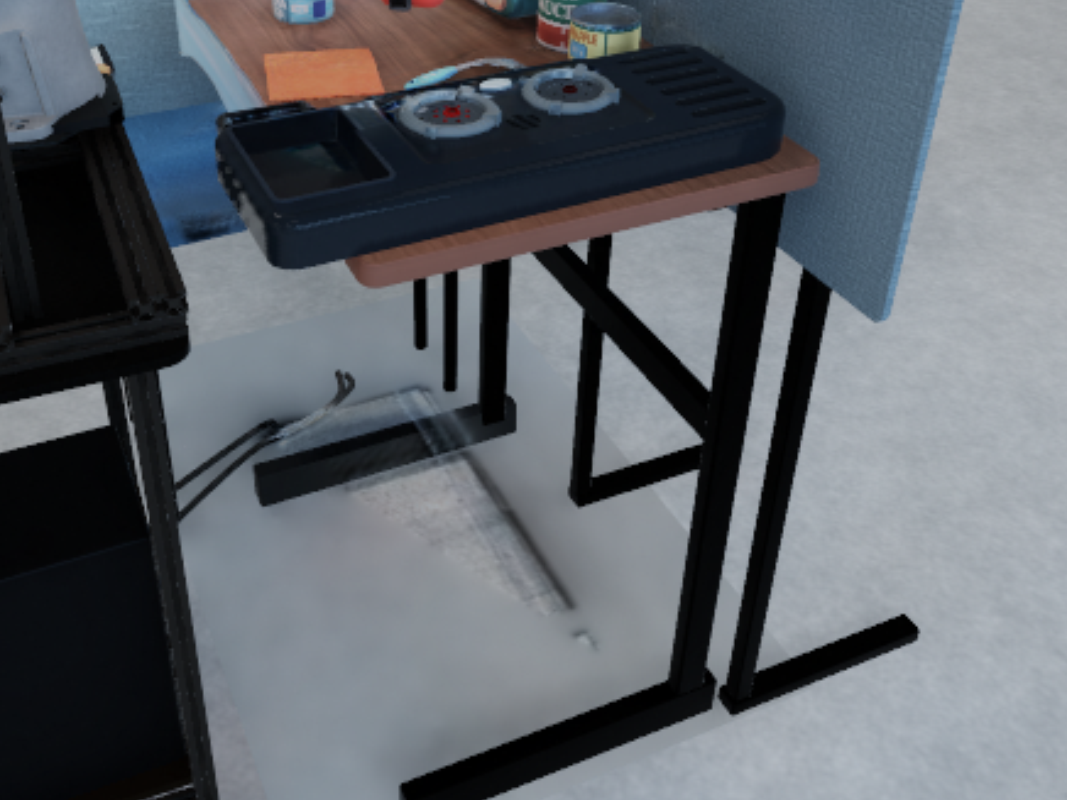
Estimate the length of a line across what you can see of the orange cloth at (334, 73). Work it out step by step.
Real span ≈ 10.5 cm
Edge pixels: (267, 77), (376, 71)
Apparent span = √((376 - 267)² + (77 - 71)²) = 109 px
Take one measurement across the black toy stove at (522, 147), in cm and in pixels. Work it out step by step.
Real span ≈ 47.0 cm
Edge pixels: (228, 196), (785, 104)
Apparent span = √((785 - 228)² + (196 - 104)²) = 565 px
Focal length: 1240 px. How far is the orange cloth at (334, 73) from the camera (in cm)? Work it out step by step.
Distance from the camera = focal length × real span / apparent span = 1240 × 10.5 / 109 = 119.4 cm
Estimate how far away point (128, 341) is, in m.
0.879
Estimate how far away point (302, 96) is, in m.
1.144
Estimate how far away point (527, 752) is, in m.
1.336
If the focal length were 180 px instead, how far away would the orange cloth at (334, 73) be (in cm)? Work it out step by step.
Distance from the camera = focal length × real span / apparent span = 180 × 10.5 / 109 = 17.3 cm
